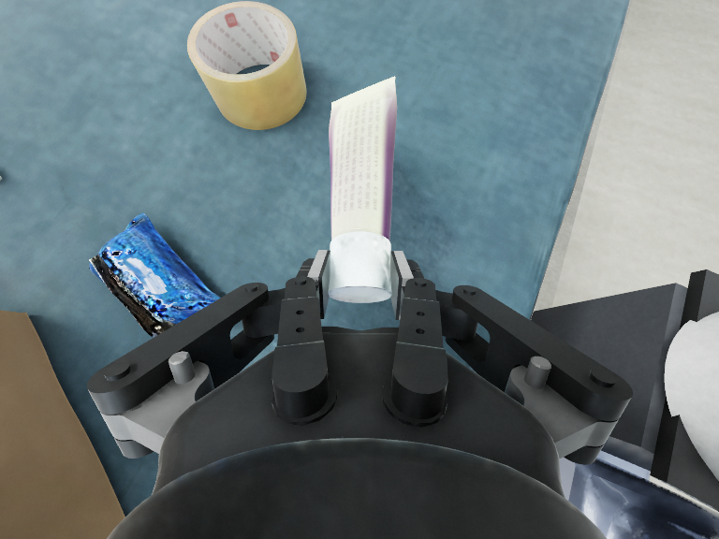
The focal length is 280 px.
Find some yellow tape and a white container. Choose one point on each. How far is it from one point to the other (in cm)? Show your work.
Yellow tape: pixel (283, 82), depth ≈ 23.9 cm
White container: pixel (361, 133), depth ≈ 17.2 cm
Offset in the image plane ≈ 10.1 cm
Depth offset = 23.9 - 17.2 = 6.7 cm
Straight-line distance = √(offset in the image plane² + depth offset²) = √(10.1² + 6.7²) = 12.1 cm
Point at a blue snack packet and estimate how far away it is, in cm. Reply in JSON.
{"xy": [161, 289], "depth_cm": 19.6}
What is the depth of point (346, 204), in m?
0.153
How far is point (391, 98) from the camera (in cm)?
18.7
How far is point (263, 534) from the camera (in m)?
0.023
